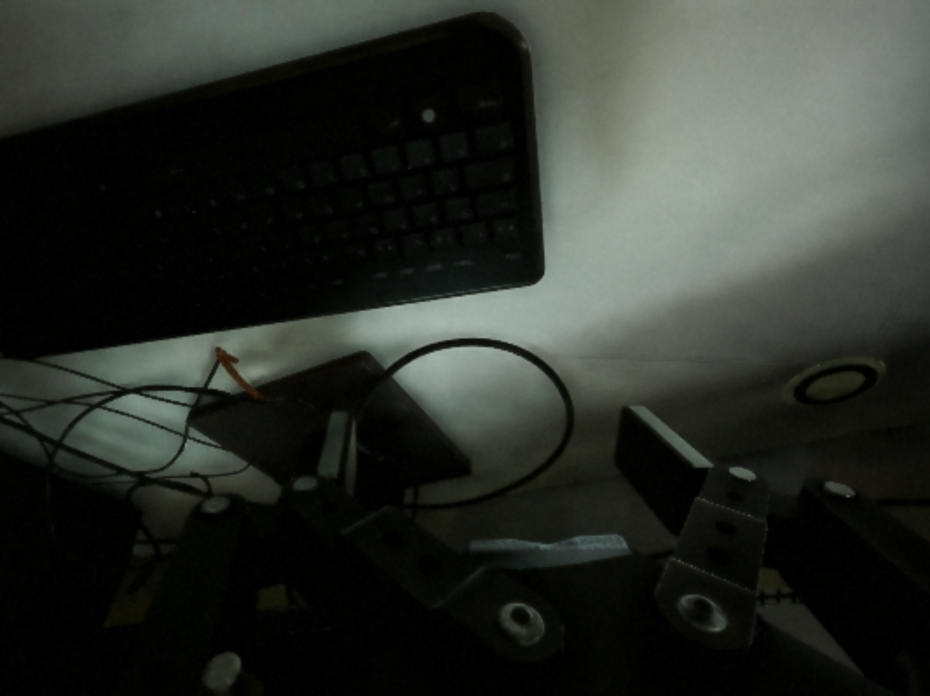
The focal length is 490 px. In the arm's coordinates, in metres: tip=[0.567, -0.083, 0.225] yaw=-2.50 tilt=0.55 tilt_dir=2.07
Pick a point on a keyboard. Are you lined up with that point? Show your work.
Keyboard: at (424, 122)
Spot straight below the gripper: (468, 169)
Error right in the image ~ -0.026 m
Error up in the image ~ 0.024 m
Image right, in the arm's axes = (cos(yaw), sin(yaw)) = (cos(-2.50), sin(-2.50)) = (-0.801, -0.598)
Image up, in the arm's axes = (-sin(yaw), cos(yaw)) = (0.598, -0.801)
Move = error right * image right + error up * image up = -0.026 * (-0.801, -0.598) + 0.024 * (0.598, -0.801) = (0.035, -0.004) m
Target = tip + move = (0.567, -0.083) + (0.035, -0.004) = (0.602, -0.087) m
Distance to move = sqrt(0.035**2 + (-0.004)**2) = 0.035 m
Lined up (within 0.02 m)? 0.035 >= 0.02, so no
